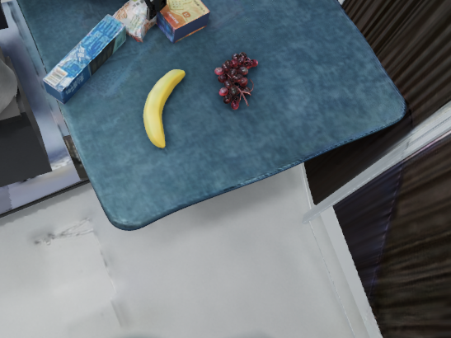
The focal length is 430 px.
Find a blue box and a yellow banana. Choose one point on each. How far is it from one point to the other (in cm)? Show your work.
Blue box: pixel (106, 30), depth ≈ 90.1 cm
Yellow banana: pixel (157, 139), depth ≈ 84.9 cm
Gap in the image plane ≈ 25.3 cm
Depth gap = 90.1 − 84.9 = 5.2 cm
Total distance = √(gap in the image plane² + depth gap²) = √(25.3² + 5.2²) = 25.8 cm
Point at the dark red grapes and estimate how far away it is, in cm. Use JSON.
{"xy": [237, 72], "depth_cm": 93.7}
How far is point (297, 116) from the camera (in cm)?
93.1
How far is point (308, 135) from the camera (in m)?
0.92
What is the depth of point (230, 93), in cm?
90.2
